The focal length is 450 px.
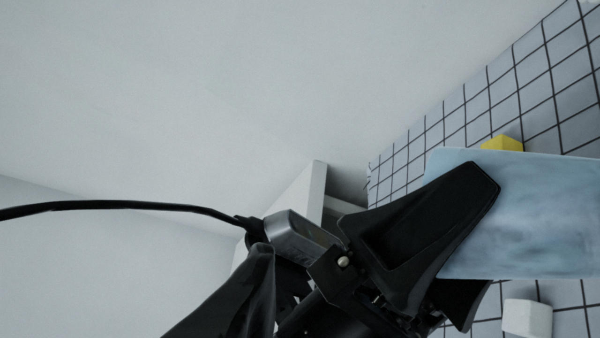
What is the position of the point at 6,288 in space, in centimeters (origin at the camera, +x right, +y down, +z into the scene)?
(-72.5, 29.3, 110.7)

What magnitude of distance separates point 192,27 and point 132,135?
0.377 m

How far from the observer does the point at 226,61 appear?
717mm

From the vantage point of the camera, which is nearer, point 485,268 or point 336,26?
point 485,268

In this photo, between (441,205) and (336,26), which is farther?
(336,26)

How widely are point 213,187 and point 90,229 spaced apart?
0.409 meters

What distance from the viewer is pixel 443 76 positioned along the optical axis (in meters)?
0.680

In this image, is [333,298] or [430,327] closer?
[333,298]

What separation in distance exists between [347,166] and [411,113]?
21.8 centimetres

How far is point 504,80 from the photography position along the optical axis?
1.960ft

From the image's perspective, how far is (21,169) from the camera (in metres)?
1.176

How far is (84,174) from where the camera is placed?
1.151 meters

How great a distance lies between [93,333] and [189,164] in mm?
517

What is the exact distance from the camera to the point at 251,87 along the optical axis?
0.764 m

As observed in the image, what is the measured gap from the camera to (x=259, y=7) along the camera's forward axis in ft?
2.017

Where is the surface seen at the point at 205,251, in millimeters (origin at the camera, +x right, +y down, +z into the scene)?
(-284, 249, 1348)

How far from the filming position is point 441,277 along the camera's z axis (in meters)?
0.244
